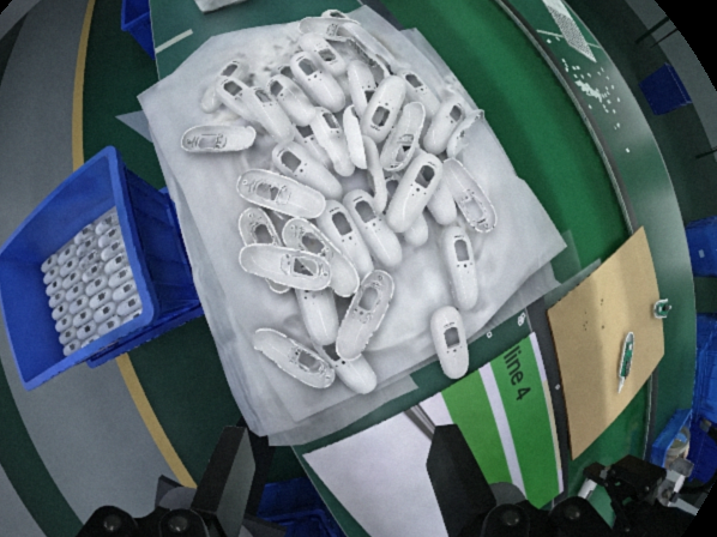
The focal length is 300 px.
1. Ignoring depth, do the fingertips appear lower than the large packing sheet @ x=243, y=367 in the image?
Yes.
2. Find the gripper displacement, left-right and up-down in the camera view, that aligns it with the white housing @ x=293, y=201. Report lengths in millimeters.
In the plane at right angles to the fingers, the tool must move to align with the white housing @ x=293, y=201 by 46 mm to the left and 94 mm up.
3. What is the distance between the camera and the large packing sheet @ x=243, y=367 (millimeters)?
The camera sees the large packing sheet @ x=243, y=367 at a depth of 325 mm.
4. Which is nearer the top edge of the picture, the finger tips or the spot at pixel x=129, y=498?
The finger tips are nearer the top of the picture than the spot at pixel x=129, y=498.
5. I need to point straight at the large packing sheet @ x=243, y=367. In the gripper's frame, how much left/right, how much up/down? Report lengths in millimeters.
In the end effector's frame, pointing the fingers straight at the large packing sheet @ x=243, y=367 calls for a shift of 107 mm to the left and 89 mm down.
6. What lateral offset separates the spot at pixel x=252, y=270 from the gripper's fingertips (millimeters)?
The left-right offset of the spot at pixel x=252, y=270 with respect to the end effector is 88 mm to the left.
